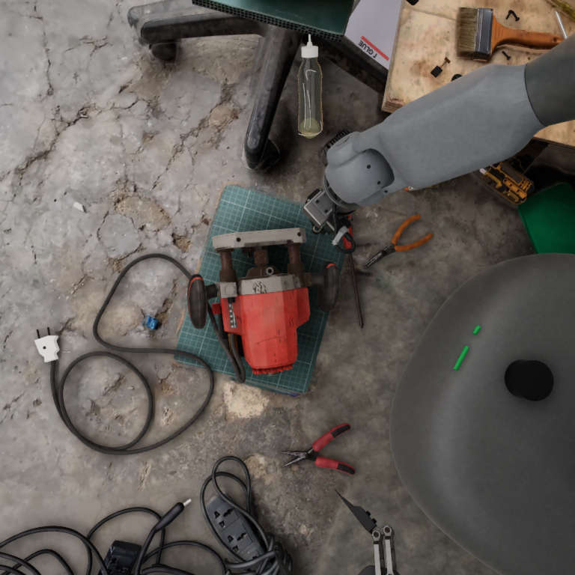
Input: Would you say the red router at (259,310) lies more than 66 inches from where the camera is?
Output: no
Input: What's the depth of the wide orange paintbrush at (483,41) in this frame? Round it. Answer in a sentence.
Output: The depth at the wide orange paintbrush at (483,41) is 35 inches.
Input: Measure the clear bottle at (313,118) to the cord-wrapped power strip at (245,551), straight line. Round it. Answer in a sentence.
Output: Taking depth into account, the clear bottle at (313,118) and the cord-wrapped power strip at (245,551) are 33 inches apart.
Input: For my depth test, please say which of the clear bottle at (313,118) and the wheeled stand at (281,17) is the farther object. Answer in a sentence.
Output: Out of the clear bottle at (313,118) and the wheeled stand at (281,17), the one further from the camera is the clear bottle.
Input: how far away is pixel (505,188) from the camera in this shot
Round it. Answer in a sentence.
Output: Relative to the camera, pixel (505,188) sits at a depth of 41 inches.
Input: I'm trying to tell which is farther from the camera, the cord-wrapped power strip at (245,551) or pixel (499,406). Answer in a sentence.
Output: Comparing how far the cord-wrapped power strip at (245,551) and pixel (499,406) are from the camera, the farther is the cord-wrapped power strip at (245,551).
